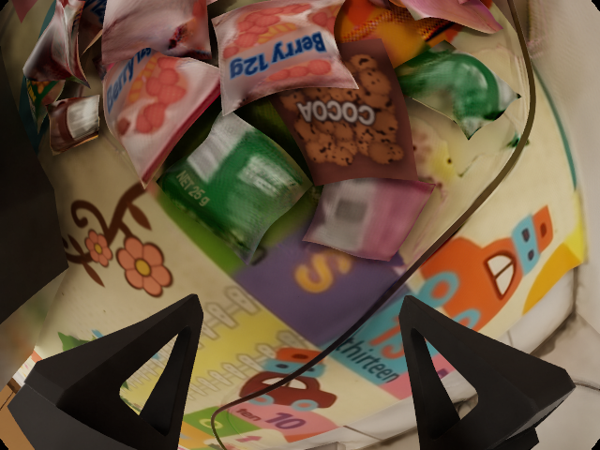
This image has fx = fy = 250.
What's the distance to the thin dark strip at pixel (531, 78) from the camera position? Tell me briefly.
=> Close to 11.4 cm.
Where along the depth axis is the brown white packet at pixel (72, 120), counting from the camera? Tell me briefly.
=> Close to 14.0 cm.
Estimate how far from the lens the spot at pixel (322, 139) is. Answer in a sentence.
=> I'd estimate 15.3 cm.
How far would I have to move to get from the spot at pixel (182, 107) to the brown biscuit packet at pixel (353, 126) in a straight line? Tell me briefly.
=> Somewhere around 11.6 cm.
